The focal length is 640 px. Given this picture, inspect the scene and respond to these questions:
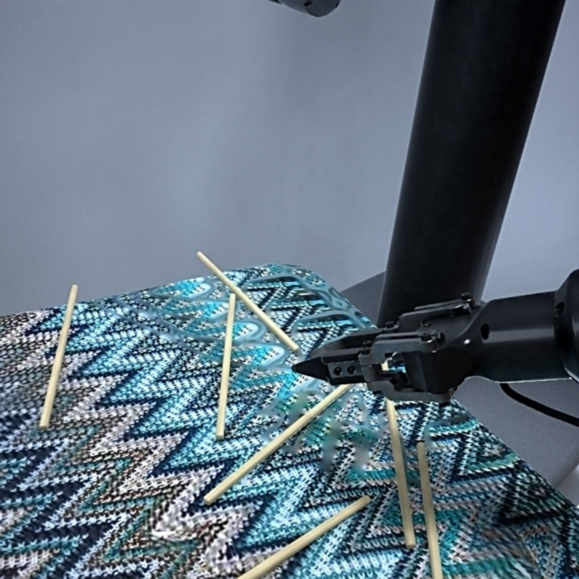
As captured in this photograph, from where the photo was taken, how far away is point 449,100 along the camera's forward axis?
0.674 m

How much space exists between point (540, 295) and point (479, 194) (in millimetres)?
386

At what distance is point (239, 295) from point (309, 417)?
184 mm

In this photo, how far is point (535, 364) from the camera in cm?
34.3

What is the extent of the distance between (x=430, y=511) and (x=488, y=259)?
42.3cm

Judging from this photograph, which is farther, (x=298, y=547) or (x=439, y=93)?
(x=439, y=93)

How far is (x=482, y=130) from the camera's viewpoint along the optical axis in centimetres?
67.5

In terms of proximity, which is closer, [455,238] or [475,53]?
[475,53]

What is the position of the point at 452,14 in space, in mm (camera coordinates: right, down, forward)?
(164, -276, 640)

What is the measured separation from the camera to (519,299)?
0.357 meters

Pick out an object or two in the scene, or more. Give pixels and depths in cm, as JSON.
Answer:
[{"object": "chopstick", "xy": [246, 301], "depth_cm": 63.6}]

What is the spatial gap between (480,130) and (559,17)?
0.129 m

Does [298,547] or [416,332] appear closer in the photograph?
[416,332]

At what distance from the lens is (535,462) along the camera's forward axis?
0.815 m

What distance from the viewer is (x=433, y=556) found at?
40.6 cm

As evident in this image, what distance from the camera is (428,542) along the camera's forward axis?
0.417 m

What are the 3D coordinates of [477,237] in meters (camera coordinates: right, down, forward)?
(0.221, -0.061, 0.747)

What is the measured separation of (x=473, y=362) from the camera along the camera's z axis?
356 mm
